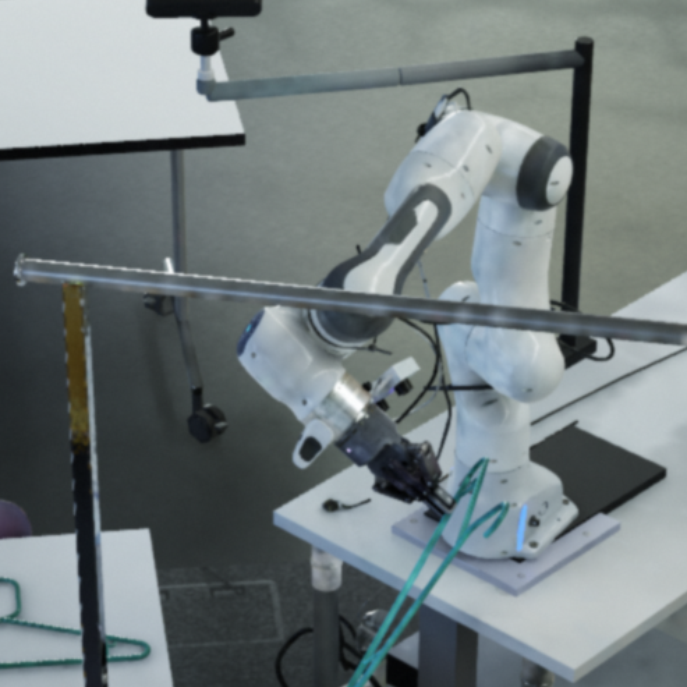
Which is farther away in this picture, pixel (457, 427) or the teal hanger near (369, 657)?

pixel (457, 427)

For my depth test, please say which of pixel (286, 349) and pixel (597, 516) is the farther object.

pixel (597, 516)

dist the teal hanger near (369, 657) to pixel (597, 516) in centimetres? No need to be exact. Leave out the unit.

92

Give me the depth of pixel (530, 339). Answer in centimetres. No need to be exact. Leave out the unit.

403

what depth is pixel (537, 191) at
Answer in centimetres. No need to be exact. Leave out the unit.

385

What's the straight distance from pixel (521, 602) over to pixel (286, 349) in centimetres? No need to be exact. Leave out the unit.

75

